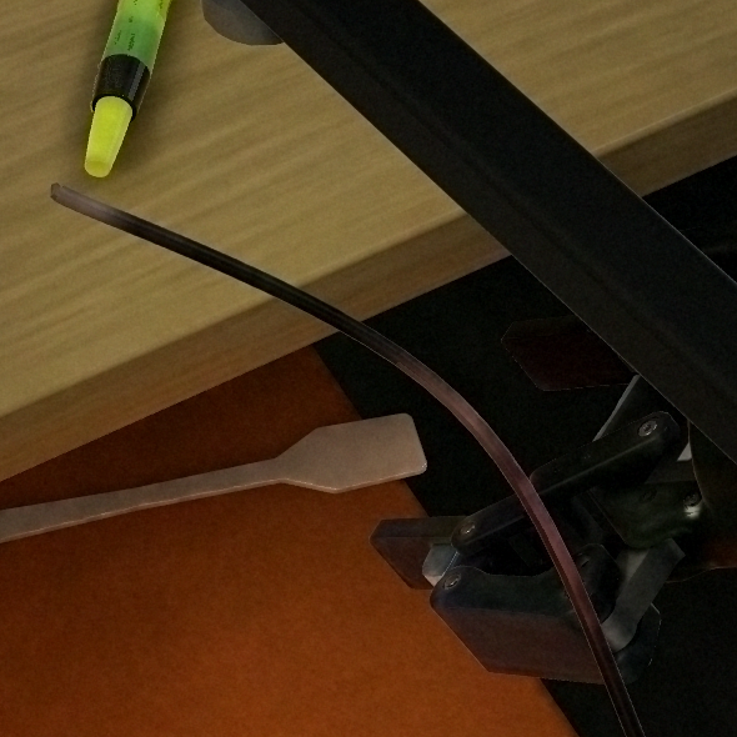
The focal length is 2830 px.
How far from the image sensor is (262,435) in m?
0.866

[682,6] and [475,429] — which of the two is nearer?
[475,429]

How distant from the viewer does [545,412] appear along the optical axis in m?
1.566

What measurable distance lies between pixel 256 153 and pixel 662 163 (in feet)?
0.359

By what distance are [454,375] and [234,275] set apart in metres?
1.009

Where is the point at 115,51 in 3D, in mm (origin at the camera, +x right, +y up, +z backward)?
(-66, 82, -732)

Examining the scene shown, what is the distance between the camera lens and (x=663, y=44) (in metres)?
0.758

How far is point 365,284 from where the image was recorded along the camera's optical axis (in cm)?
72.2

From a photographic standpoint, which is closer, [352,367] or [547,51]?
[547,51]

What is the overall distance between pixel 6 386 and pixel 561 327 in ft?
0.556

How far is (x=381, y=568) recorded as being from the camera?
0.837 metres

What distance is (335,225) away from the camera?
0.718 meters

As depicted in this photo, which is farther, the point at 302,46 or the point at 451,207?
the point at 451,207

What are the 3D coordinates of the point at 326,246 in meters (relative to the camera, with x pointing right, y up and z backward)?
(-0.011, 0.031, -0.714)

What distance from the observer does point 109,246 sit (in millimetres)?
713

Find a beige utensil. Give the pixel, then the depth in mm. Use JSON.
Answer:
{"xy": [355, 444], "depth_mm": 861}

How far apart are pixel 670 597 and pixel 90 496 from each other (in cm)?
69.5

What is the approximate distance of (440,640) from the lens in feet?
2.698
